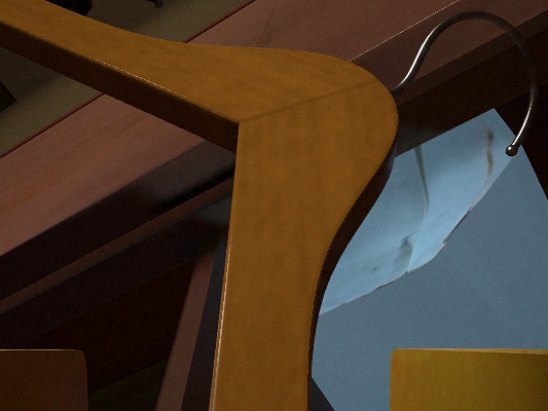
How much distance separates the camera from the brown wooden hanger at (293,235), in cm?
Answer: ~16.2 centimetres
camera to the spot at pixel (484,359) distance pls
Measure in cm.
Answer: ~6.0 centimetres
Who is nearer to the camera, the spot at pixel (47,157) or the spot at pixel (66,245)?
Answer: The spot at pixel (66,245)
